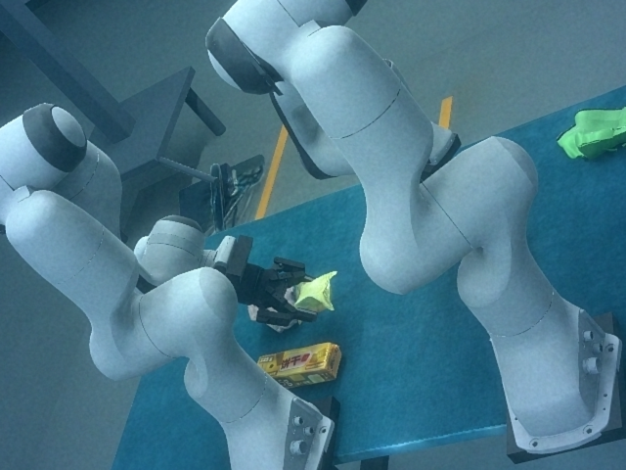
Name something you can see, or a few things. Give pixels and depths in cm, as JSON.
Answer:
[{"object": "lime green cloth", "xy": [610, 124], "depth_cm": 179.0}, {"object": "yellow snack packet", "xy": [309, 359], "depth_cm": 181.4}, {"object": "pale yellow-green packet", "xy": [321, 294], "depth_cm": 179.4}]

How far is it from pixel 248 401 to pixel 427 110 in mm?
2172

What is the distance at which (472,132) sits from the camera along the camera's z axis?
3.35 m

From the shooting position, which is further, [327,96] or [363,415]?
[363,415]

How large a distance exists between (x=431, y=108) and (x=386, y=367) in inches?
78.38

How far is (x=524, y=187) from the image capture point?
1.27 meters

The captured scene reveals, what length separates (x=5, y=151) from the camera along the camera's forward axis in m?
1.39

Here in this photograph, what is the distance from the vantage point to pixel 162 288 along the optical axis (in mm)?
1523

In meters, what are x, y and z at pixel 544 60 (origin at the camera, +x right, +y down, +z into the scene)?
(0.769, -0.580, 3.378)

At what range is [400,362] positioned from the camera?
1.73 m

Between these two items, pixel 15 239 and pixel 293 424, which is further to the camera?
pixel 293 424

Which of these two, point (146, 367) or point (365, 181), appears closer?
point (365, 181)

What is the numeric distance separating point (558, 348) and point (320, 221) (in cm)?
86.6

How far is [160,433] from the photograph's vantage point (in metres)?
2.01

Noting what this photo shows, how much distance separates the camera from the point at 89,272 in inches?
55.62

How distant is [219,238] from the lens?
2376 mm

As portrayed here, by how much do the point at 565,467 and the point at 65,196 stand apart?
1330 millimetres

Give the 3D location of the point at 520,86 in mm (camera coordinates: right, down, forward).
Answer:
(687, -490, 3358)
